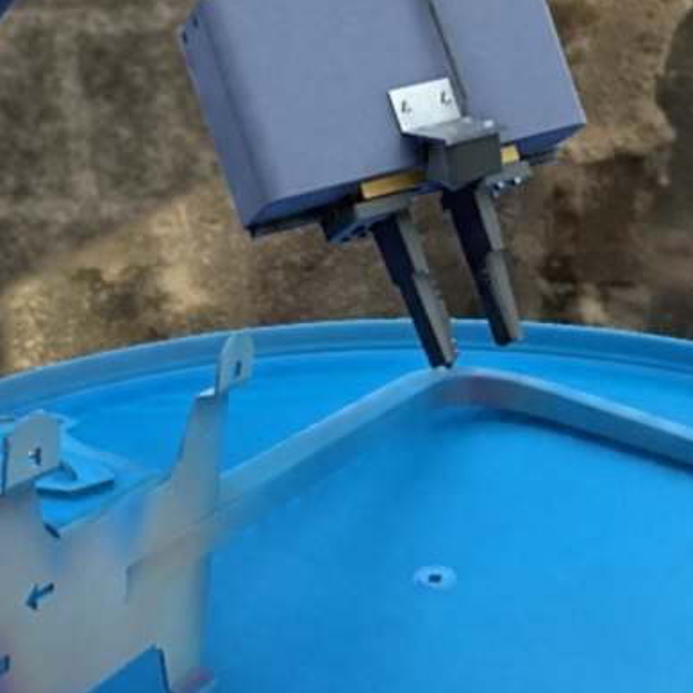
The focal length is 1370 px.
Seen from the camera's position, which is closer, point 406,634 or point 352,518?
point 406,634

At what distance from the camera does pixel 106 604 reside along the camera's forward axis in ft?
1.464

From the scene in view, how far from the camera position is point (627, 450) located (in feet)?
2.290

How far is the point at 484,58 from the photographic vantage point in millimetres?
565

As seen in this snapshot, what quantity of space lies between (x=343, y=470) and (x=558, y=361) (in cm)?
18.9

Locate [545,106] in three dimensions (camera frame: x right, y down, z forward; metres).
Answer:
(0.083, -0.099, 0.571)

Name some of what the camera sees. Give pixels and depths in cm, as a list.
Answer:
- metal mounting bracket (109,583): 44.5 cm

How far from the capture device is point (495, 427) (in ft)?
2.381

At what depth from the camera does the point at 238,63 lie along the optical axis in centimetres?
52.8

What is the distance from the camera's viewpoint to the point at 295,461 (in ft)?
1.855

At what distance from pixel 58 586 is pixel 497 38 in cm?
29.3

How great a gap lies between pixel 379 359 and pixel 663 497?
233 mm

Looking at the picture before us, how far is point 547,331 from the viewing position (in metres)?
0.833

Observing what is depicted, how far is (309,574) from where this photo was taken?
0.609 meters

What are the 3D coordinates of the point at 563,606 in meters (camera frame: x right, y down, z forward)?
(0.093, 0.111, 0.580)

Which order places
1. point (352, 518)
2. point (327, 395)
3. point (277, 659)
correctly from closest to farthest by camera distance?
point (277, 659), point (352, 518), point (327, 395)

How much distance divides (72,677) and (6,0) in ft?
1.299
